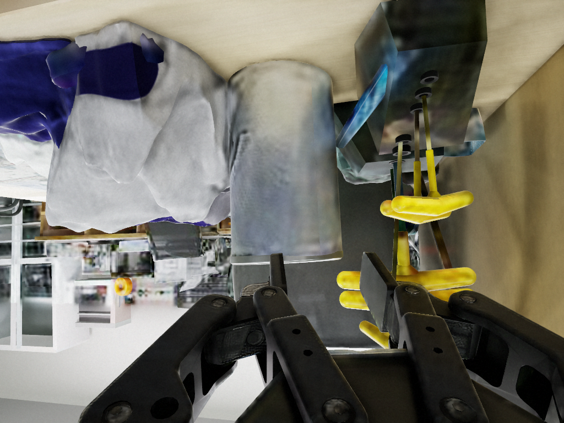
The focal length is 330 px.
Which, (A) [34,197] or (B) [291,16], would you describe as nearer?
(B) [291,16]

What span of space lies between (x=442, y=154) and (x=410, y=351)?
0.26 meters

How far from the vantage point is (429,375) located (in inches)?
3.10

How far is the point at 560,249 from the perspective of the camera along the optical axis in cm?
26.1

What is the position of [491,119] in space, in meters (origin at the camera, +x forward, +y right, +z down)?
(0.380, 0.238, -0.105)

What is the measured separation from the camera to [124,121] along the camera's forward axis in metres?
0.21

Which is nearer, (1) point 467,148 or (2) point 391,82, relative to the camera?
(2) point 391,82

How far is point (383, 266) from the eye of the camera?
0.15 metres

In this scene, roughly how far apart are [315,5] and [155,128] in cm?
12.4

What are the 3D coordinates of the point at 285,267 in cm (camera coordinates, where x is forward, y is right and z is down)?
(53.8, 0.6, 9.0)

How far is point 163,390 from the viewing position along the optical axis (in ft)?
0.26

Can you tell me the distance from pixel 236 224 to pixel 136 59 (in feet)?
0.42

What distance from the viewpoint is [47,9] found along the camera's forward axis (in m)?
0.19

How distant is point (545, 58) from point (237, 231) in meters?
0.28

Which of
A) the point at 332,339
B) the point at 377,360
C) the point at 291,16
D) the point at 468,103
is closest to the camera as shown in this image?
the point at 377,360

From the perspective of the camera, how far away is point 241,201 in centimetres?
25.7

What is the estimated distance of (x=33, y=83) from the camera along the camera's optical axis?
0.24 m
